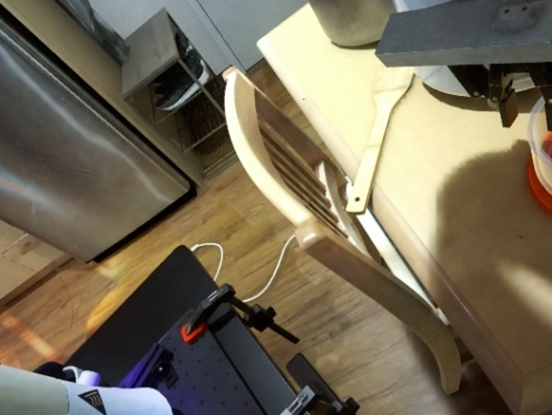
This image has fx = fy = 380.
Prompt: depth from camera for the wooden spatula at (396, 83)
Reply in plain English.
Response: Maybe 61.7 centimetres.

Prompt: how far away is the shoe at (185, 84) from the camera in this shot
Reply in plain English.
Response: Around 176.3 centimetres.

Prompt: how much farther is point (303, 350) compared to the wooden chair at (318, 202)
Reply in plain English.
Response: That's about 54.8 centimetres.

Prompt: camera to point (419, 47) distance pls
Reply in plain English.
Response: Somewhere near 29.1 centimetres.

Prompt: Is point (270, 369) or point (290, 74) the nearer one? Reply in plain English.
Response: It's point (270, 369).

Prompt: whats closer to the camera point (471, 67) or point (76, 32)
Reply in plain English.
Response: It looks like point (471, 67) is nearer.

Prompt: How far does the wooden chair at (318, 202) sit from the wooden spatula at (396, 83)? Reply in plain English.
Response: Roughly 25.1 centimetres.

